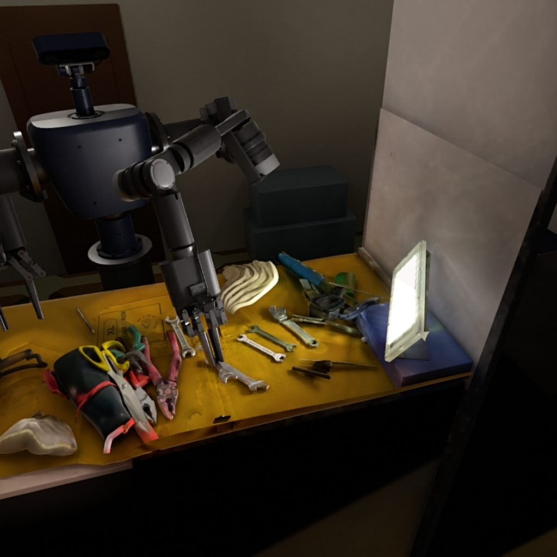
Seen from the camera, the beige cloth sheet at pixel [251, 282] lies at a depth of 102.6 centimeters.
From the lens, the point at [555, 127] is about 55.8 centimeters away.
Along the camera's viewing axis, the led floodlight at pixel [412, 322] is 74.8 centimeters out.
